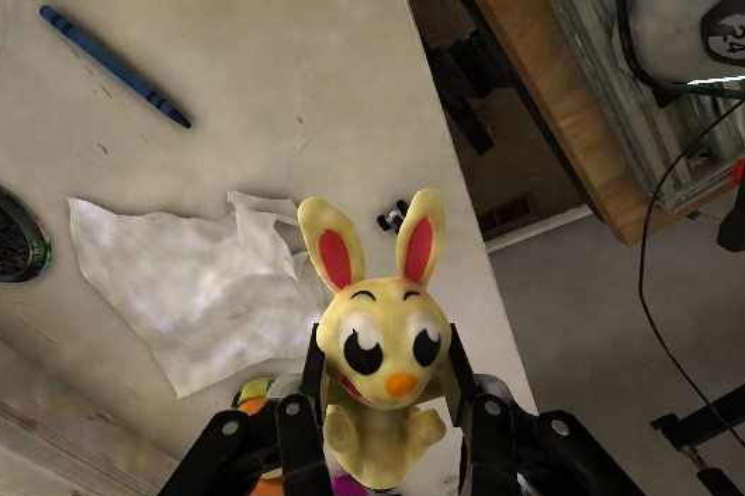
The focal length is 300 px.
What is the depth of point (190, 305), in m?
0.24
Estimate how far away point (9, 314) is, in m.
0.27
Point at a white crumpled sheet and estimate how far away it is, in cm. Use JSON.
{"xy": [222, 270], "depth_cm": 22.0}
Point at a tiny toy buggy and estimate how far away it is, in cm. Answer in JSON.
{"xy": [404, 205], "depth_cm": 20.7}
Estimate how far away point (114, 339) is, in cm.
28.2
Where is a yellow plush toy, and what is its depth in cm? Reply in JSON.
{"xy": [378, 366], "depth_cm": 10.6}
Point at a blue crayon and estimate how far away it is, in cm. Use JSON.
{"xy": [99, 56], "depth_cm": 16.7}
